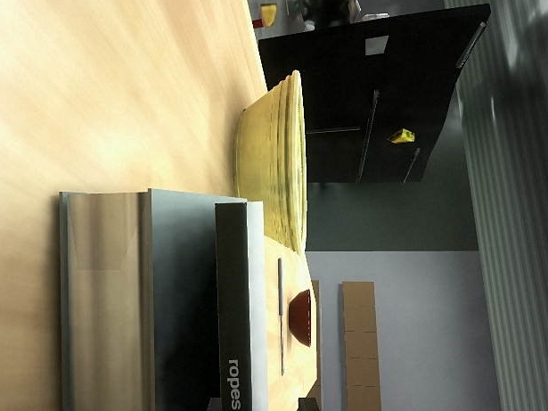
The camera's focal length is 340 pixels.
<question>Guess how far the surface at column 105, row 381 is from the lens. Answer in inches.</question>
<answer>Estimated at 4.5 in.</answer>
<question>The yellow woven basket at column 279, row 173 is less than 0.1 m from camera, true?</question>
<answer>no</answer>
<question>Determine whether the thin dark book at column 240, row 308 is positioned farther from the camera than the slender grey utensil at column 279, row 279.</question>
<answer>no</answer>
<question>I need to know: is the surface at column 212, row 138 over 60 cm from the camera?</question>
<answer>no</answer>
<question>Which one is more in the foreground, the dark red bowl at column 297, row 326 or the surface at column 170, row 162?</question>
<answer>Should be the surface at column 170, row 162.</answer>
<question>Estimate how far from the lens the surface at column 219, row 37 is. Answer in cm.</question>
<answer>32.1 cm.</answer>
